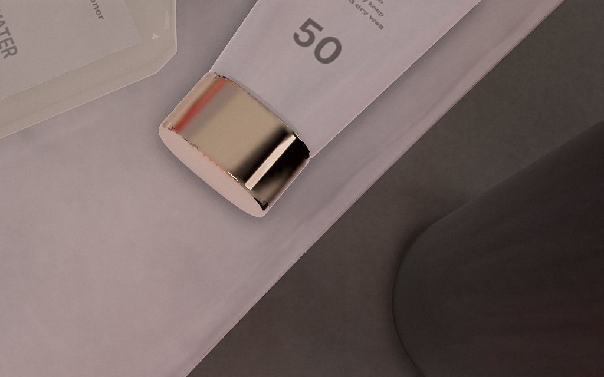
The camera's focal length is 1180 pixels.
Which is nearest the camera out of the surface at (536, 121) and the surface at (89, 29)?
Answer: the surface at (89, 29)
Which is nearest the camera out of the surface at (395, 189) and the surface at (256, 115)?
Answer: the surface at (256, 115)
I want to know how far the surface at (452, 179) is from the camera.
Answer: around 0.804 m
Guess how far the surface at (458, 205) is from the lens.
Answer: around 0.802 m
Q: distance between the surface at (536, 121) and the surface at (89, 29)?
Answer: around 0.562 m
Find the distance between the surface at (560, 59) and the camera.
Answer: around 0.822 m
Let me check the distance from the surface at (256, 115) to the surface at (458, 205).
Answer: around 0.524 m
